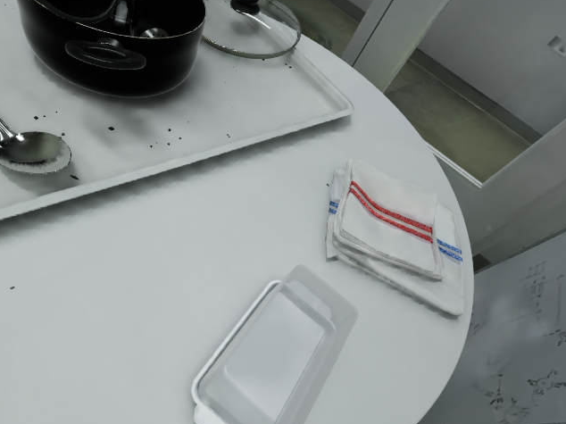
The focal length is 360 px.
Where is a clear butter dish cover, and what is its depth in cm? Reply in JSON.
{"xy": [270, 359], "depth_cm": 28.6}
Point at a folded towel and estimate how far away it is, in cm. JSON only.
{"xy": [375, 206], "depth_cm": 50.0}
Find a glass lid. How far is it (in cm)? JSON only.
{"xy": [237, 27], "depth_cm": 66.1}
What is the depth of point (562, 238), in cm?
118.4
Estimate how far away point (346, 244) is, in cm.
45.4
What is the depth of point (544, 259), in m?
1.188
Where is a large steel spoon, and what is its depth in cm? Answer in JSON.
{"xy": [30, 151], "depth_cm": 40.7}
